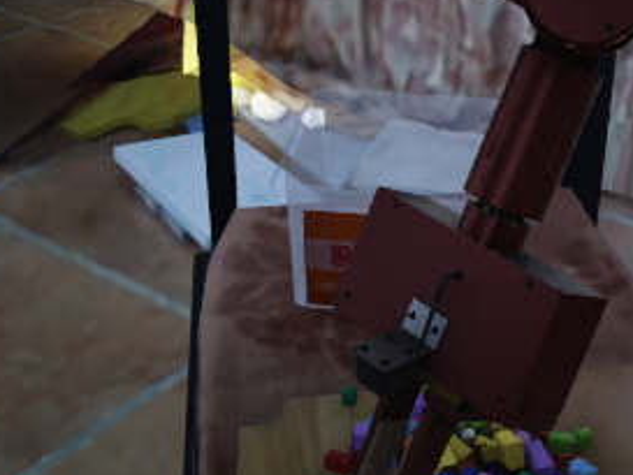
How much distance separates the camera from the yellow slab seen at (137,107)?
=> Depth: 2.29 m.
Given pixel (165,144) and pixel (555,218), return the one closer to the camera.
=> Pixel (555,218) is in front.
If you stretched a string from pixel (114,89) straight to the yellow slab seen at (137,107), how long would it be?
=> It comes to 0.11 m.
